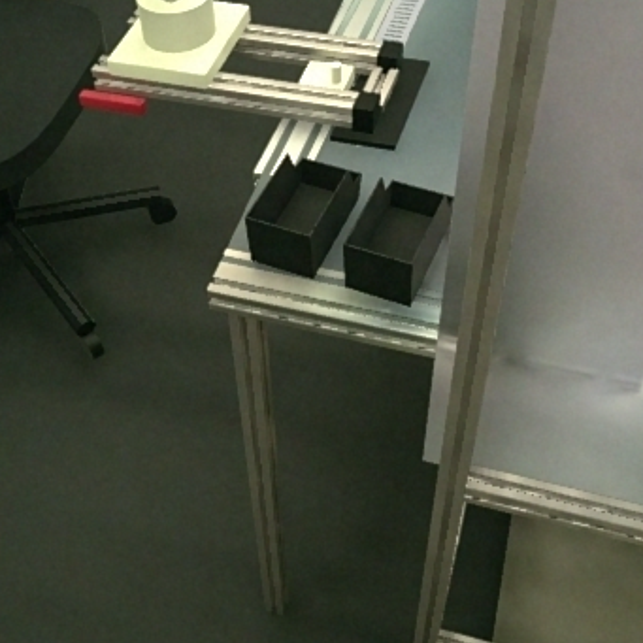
Determine the distance from the black bin at (280, 240) to the surface at (400, 34). (in m) Format: JSON Answer: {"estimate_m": 0.424}
Determine the distance from the surface at (206, 12) to the surface at (313, 304). (in m) Format: JSON Answer: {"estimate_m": 0.375}
Determine the distance from the surface at (378, 102) to the surface at (91, 579). (in m) Format: JSON Answer: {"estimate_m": 0.930}
Determine the distance from the surface at (436, 291) to the surface at (217, 242). (in m) Format: JSON Answer: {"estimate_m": 1.150}
In this photo, does the surface at (436, 291) lie less than 0.4 metres from the point the shot was taken from? Format: JSON Answer: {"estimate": false}
